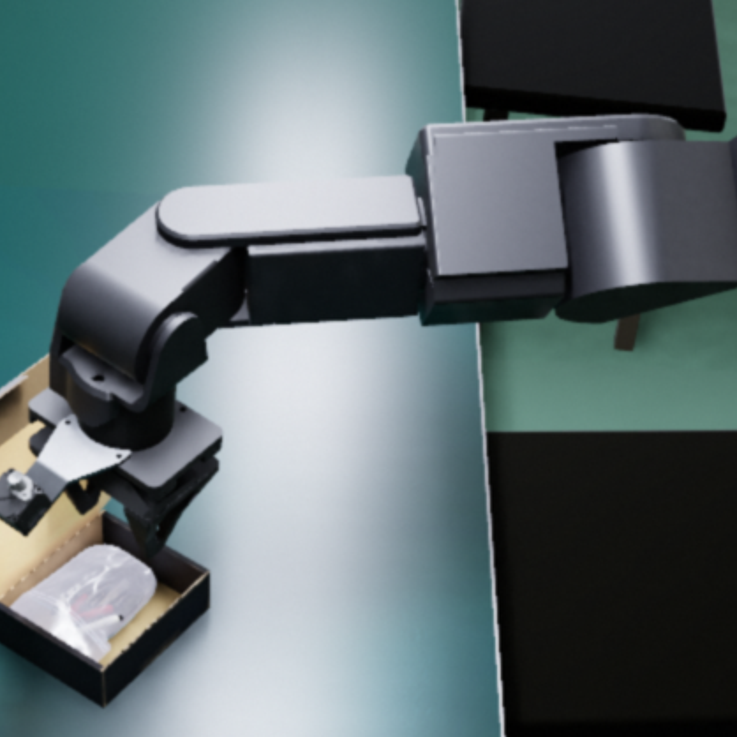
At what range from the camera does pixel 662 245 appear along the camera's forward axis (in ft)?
3.263

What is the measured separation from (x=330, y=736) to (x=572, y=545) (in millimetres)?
629

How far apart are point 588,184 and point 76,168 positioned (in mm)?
666

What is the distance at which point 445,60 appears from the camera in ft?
5.684

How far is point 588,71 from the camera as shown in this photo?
2457 mm

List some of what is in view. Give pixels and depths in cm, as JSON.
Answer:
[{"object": "stool", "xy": [684, 528], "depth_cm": 170.2}]

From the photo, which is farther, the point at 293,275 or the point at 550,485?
the point at 550,485

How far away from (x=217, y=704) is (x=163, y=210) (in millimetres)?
323

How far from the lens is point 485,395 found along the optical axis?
2638mm

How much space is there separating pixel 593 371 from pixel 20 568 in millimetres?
1682

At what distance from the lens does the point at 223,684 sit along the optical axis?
1.114m

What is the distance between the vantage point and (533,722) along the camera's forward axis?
4.958 ft

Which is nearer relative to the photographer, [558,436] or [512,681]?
[512,681]

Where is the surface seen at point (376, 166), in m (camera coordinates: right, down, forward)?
(0.007, -0.182, 1.580)

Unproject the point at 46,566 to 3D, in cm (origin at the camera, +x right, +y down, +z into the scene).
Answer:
(-21.0, 12.9, 114.2)

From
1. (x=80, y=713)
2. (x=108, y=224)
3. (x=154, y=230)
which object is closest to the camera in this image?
(x=154, y=230)

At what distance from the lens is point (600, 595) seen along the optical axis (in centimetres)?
162.8

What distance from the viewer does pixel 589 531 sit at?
1.691 metres
